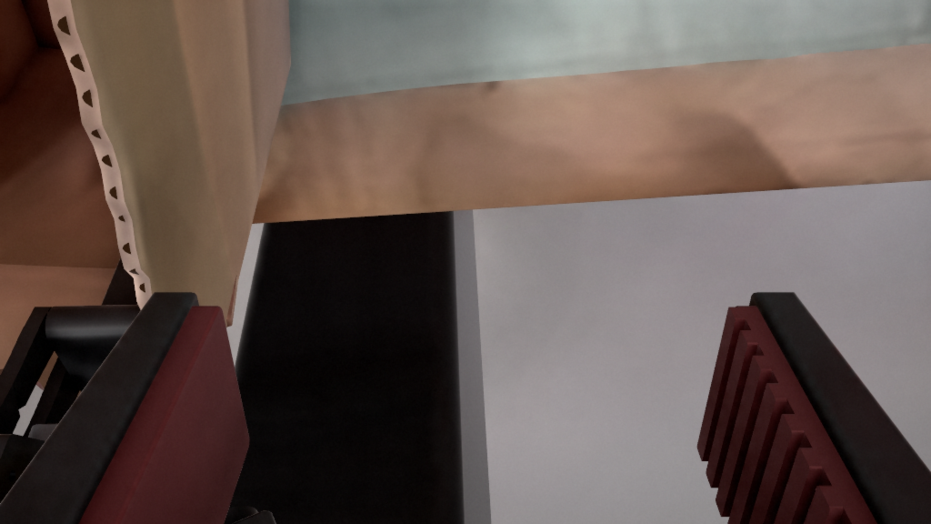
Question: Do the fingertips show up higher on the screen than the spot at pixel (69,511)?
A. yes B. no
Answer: A.

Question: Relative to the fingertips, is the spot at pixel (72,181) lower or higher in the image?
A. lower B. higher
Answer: B.

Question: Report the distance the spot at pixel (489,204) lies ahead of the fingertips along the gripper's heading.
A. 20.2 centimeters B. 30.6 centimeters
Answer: B.

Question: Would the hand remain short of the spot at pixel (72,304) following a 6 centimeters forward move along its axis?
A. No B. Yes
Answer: B.

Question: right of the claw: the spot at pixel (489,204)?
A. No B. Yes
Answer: B.

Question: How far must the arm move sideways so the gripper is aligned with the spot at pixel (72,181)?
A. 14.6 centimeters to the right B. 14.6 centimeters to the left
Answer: B.

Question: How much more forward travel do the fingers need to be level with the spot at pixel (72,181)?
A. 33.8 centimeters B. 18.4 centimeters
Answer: B.

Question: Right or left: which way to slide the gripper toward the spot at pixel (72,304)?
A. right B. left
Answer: B.

